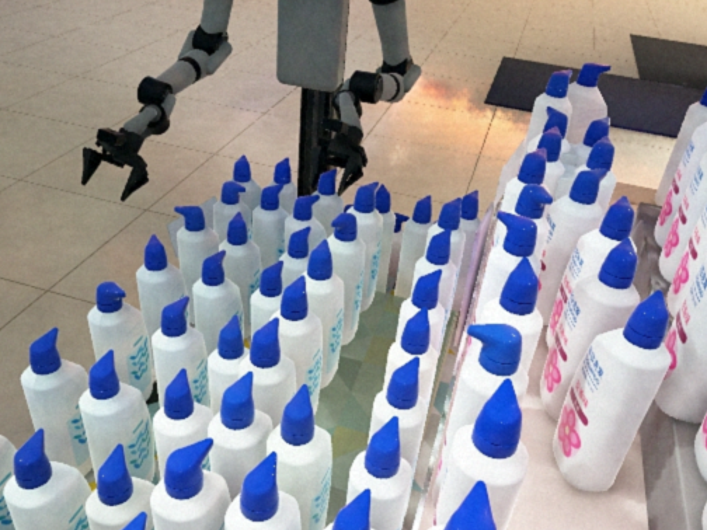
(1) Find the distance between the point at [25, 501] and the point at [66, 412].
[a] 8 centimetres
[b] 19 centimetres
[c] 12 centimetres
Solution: b
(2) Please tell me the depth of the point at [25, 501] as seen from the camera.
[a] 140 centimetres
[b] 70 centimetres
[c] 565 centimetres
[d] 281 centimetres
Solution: b
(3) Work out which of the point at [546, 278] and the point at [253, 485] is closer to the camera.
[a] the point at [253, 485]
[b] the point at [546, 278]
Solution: a
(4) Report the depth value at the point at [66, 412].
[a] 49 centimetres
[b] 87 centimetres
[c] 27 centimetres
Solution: b
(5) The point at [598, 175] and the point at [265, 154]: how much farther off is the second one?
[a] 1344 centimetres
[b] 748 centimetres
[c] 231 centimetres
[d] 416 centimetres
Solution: c
